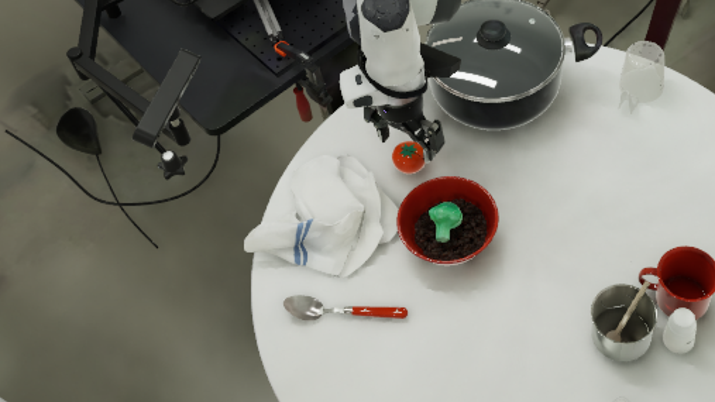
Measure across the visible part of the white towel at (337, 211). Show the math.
True size ≈ 20.1 cm
Edges: (299, 264), (367, 170)
Apparent size = sqrt((367 - 299)^2 + (264 - 170)^2) = 116 px
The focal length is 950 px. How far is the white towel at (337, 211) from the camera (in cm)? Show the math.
Distance from the camera = focal length * true size / apparent size = 950 * 20.1 / 116 = 164.6 cm
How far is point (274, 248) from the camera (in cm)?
154.5
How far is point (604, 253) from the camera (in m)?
1.514
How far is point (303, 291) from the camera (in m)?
1.507
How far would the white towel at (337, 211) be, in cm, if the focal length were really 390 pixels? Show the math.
Distance from the camera = focal length * true size / apparent size = 390 * 20.1 / 116 = 67.6 cm
